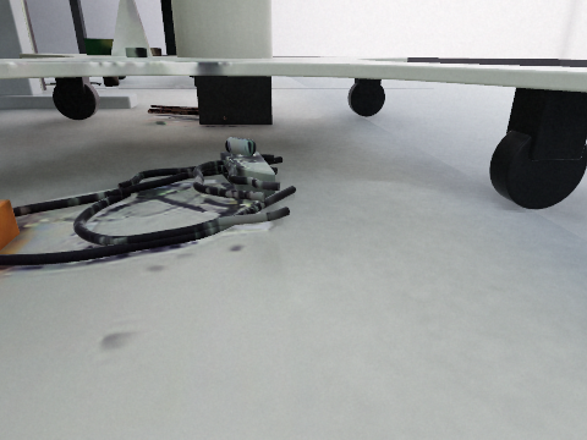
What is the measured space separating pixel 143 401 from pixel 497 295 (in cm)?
20.4

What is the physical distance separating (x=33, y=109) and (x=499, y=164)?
1027mm

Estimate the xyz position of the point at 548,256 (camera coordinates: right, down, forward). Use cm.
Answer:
(18.8, 2.6, 28.7)

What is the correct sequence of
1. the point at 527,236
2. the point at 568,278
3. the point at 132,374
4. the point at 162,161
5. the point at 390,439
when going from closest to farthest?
the point at 390,439 < the point at 132,374 < the point at 568,278 < the point at 527,236 < the point at 162,161

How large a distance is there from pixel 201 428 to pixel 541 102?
348 millimetres

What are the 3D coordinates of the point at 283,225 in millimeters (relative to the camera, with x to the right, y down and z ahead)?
(-9, 5, 337)

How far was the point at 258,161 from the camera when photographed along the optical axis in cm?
41.9

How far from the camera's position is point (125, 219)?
0.35 m

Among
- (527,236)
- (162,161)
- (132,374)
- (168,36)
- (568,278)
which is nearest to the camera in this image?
(132,374)

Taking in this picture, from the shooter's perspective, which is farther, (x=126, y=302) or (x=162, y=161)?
(x=162, y=161)

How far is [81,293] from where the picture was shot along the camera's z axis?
24.3 centimetres

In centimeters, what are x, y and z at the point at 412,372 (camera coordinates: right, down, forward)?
(5.6, 7.1, 18.3)

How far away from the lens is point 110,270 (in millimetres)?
268

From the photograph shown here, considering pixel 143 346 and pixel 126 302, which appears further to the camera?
pixel 126 302

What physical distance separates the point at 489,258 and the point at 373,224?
3.76 inches

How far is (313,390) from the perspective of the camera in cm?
17.4

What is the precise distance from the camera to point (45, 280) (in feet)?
0.84

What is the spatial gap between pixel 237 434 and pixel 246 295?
0.10 meters

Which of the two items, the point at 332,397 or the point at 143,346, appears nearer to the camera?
the point at 332,397

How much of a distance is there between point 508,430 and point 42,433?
0.18 meters

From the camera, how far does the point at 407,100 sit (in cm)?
118.7

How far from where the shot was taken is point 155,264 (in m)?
0.28

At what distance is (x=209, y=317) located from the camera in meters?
0.22
